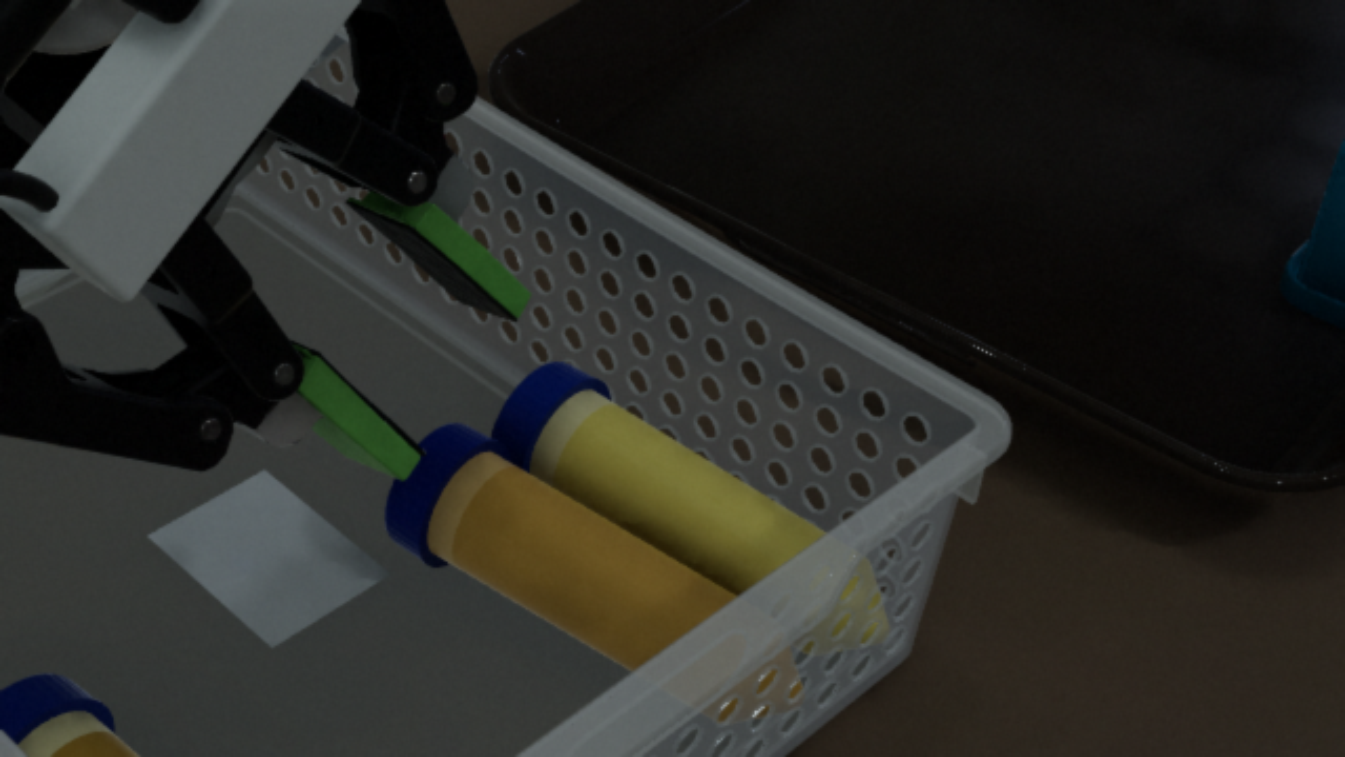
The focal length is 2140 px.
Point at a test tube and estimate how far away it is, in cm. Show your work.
Position in the image: (509, 516)
Endpoints: (544, 619), (604, 517)
Size in the image = sqrt((604 - 544)^2 + (619 - 517)^2) = 118 px
Physical size ≈ 2.8 cm
Depth = focal length * physical size / size in the image = 2140 * 2.8 / 118 = 50.8 cm
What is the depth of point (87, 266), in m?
0.289
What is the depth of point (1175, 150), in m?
0.677
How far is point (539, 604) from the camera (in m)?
0.496
